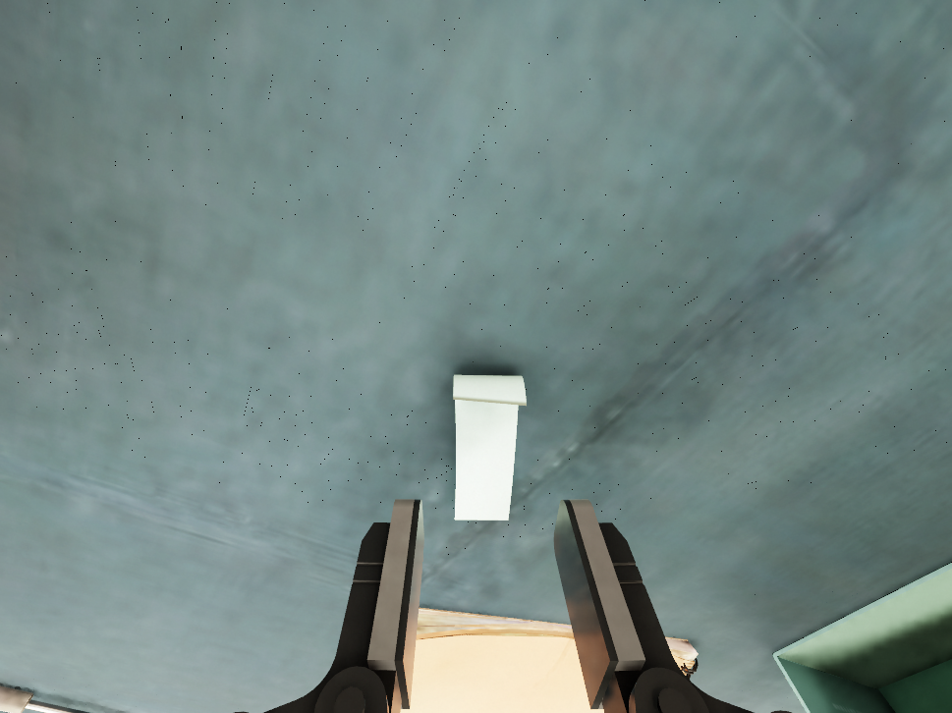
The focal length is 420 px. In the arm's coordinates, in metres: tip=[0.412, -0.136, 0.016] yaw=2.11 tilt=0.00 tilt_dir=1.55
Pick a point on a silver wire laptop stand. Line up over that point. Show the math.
Silver wire laptop stand: pixel (11, 700)
Where the gripper would land: (484, 451)
Error right in the image ≈ -0.245 m
Error up in the image ≈ -0.179 m
Image right, in the arm's axes = (cos(yaw), sin(yaw)) = (cos(2.11), sin(2.11)) = (-0.513, 0.858)
Image up, in the arm's axes = (-sin(yaw), cos(yaw)) = (-0.858, -0.513)
Move = error right × image right + error up × image up = -0.245 × (-0.513, 0.858) + (-0.179) × (-0.858, -0.513) = (0.279, -0.118) m
Target = tip + move = (0.412, -0.136) + (0.279, -0.118) = (0.691, -0.254) m
Length of the move = √(0.279² + (-0.118)²) = 0.303 m
Lined up before the move (within 0.02 m)? 0.303 ≥ 0.02, so no
